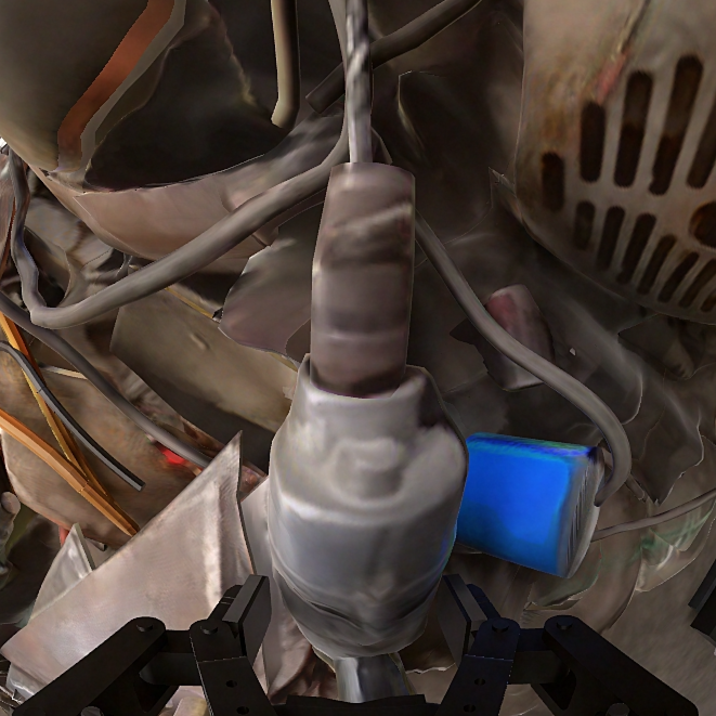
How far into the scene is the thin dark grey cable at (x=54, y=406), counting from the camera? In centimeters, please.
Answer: 12.4 cm
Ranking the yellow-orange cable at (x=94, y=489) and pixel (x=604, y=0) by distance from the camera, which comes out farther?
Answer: the yellow-orange cable at (x=94, y=489)
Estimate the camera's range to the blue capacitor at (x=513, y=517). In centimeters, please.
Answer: 11.7 cm
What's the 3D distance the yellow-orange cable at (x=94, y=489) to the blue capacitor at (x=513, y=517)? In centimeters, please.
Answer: 17.3 cm
